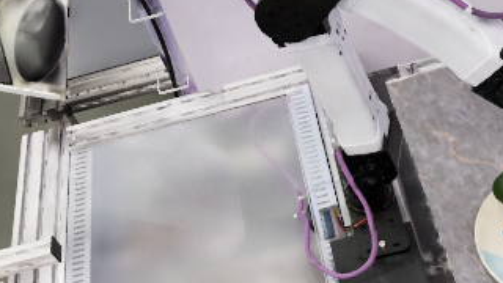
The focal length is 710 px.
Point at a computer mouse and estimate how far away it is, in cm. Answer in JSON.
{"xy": [35, 43], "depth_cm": 77.7}
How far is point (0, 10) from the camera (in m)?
0.84
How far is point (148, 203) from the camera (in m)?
1.10
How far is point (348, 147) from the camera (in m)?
0.87
